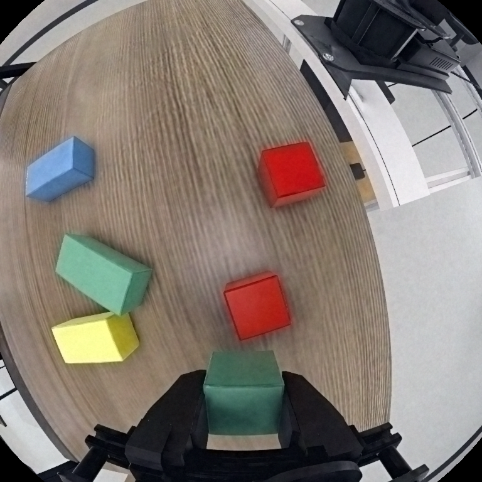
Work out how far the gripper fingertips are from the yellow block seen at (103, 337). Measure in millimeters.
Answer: 89 mm
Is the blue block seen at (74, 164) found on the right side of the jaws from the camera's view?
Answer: No
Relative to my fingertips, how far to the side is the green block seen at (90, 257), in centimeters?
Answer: Left: 9.1 cm
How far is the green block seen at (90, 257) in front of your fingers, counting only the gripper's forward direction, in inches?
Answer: 0.9 in
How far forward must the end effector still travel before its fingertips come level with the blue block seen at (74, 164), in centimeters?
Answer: 2.7 cm
